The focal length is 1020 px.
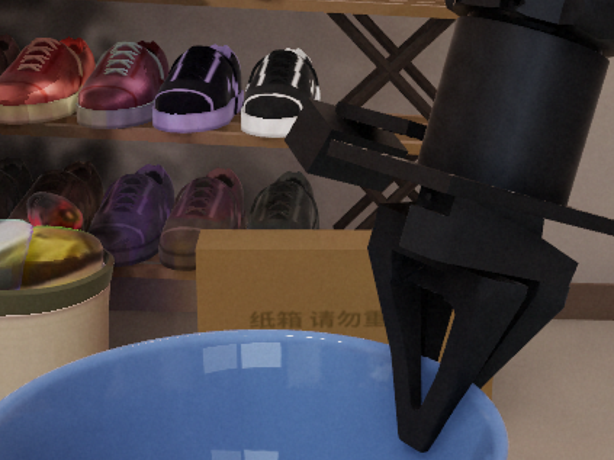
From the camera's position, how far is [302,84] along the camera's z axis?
1.58 metres

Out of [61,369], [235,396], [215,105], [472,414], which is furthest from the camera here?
[215,105]

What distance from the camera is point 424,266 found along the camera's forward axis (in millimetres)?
367

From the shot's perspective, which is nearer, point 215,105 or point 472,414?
point 472,414

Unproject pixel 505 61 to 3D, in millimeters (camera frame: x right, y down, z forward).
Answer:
(66, -56, 338)

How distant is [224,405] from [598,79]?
0.627 ft

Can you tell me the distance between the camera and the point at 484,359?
0.35 metres

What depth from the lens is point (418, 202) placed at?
1.090ft

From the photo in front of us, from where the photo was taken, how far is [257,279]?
1.42 metres

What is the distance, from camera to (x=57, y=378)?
1.231 feet

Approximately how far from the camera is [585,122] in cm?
34.8

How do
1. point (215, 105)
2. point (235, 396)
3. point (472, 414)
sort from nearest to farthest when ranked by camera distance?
point (472, 414), point (235, 396), point (215, 105)

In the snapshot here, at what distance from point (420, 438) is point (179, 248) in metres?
1.23

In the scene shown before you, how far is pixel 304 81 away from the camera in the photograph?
5.213 ft

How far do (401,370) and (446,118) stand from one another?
0.10 m

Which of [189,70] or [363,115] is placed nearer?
[363,115]

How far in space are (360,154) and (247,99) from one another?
1.21m

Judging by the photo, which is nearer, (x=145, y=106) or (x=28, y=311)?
(x=28, y=311)

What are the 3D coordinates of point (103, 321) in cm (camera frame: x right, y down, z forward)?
(-27.8, 12.8, 145.7)

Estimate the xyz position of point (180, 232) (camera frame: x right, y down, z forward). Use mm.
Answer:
(-189, 5, 1594)

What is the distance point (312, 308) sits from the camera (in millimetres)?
1428

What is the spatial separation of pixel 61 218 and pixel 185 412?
1.14 m

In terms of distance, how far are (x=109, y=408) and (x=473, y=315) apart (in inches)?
5.64
